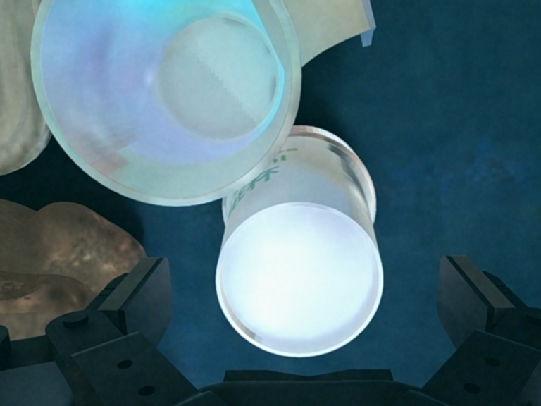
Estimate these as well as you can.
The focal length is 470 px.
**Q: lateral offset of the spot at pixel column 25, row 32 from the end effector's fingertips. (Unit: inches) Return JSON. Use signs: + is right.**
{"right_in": -4.1}

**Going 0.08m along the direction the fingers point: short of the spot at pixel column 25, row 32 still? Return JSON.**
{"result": false}

